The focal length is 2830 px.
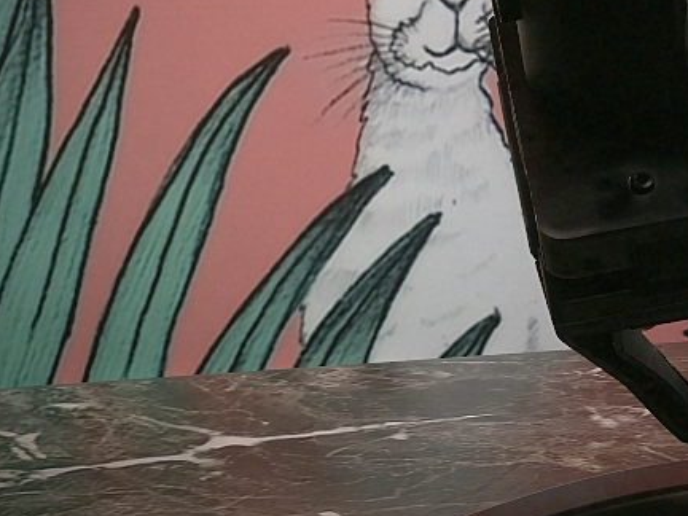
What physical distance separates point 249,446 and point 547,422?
110 mm

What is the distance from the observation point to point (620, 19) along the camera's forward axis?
57.9 centimetres

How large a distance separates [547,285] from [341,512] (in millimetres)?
264

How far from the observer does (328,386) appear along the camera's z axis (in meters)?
1.008

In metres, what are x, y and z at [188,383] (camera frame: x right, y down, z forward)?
(-0.055, 0.044, 1.003)

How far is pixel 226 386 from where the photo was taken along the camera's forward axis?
100.2 centimetres

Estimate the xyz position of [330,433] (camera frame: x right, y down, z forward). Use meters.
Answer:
(-0.005, 0.059, 0.946)

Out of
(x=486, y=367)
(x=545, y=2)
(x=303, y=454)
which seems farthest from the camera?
(x=486, y=367)

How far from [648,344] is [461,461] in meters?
0.276

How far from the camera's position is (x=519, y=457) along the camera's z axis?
3.041ft

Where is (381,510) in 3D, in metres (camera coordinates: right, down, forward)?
(0.011, 0.077, 0.863)

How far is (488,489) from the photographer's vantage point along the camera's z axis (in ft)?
2.918

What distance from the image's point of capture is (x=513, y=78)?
24.58 inches

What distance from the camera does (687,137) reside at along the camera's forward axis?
60.4cm

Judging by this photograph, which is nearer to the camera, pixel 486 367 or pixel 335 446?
pixel 335 446

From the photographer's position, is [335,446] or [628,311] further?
[335,446]

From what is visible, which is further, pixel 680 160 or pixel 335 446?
pixel 335 446

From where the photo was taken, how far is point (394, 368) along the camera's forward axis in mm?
1036

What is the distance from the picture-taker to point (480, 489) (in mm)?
889

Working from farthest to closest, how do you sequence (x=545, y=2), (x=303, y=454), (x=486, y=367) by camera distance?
1. (x=486, y=367)
2. (x=303, y=454)
3. (x=545, y=2)

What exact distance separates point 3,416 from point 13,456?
4.7cm

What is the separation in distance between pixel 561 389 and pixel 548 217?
427 mm

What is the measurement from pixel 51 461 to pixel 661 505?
9.55 inches
